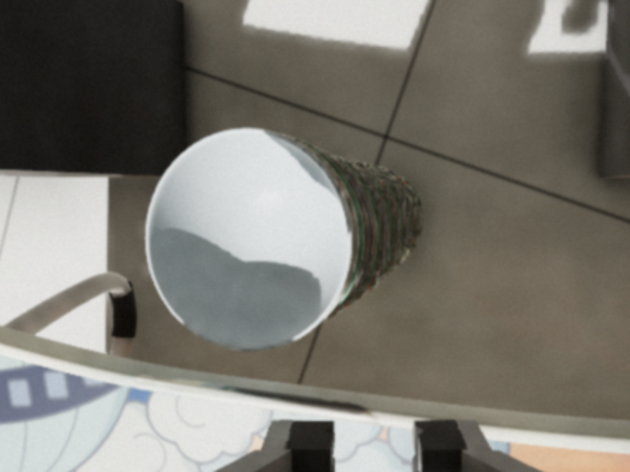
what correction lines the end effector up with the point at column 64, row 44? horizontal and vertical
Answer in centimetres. 17.4 centimeters left and 14.5 centimeters up.
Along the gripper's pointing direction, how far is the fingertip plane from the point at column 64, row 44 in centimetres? Around 19.7 centimeters to go.
